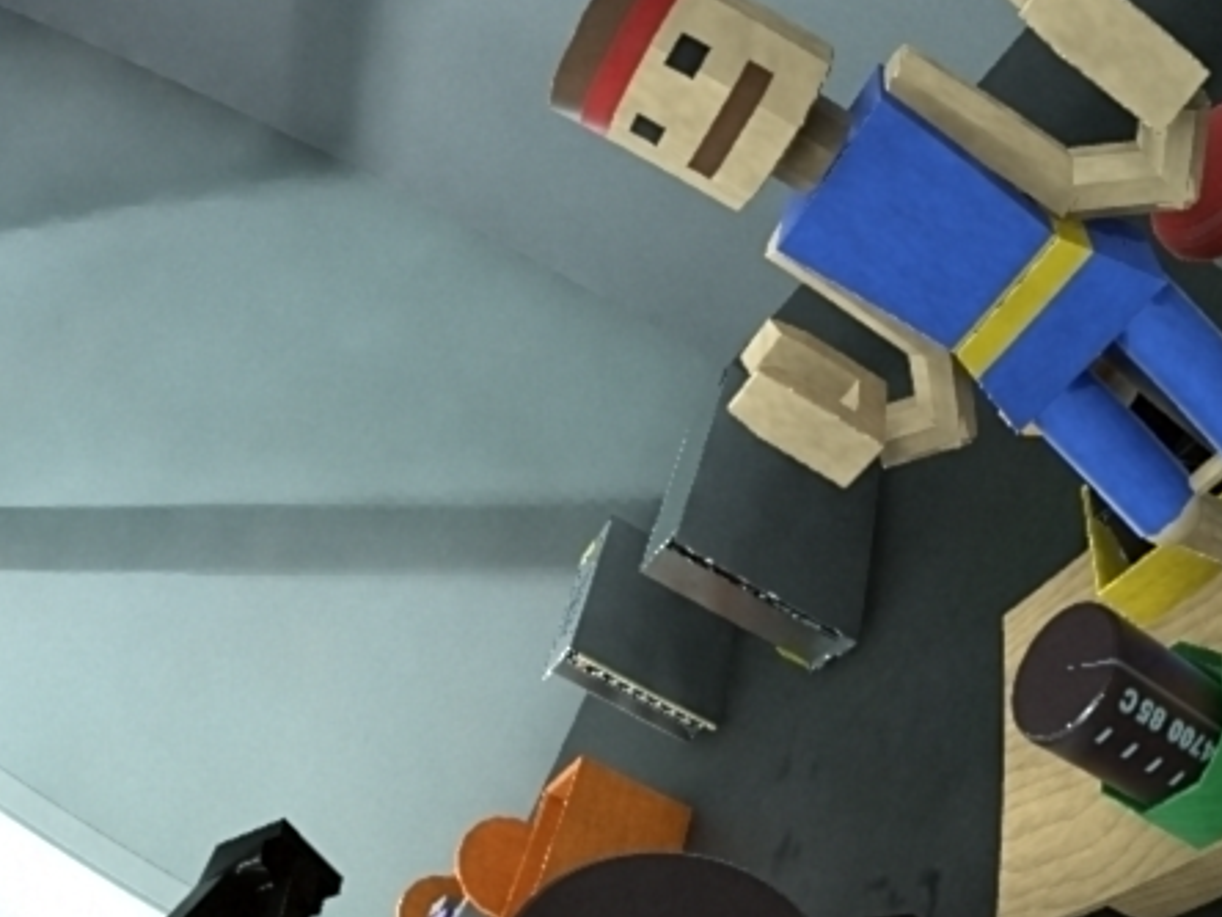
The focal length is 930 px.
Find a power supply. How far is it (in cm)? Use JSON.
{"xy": [681, 681], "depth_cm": 51.3}
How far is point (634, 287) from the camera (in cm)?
99.9
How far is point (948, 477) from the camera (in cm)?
39.1
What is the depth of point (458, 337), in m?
0.97
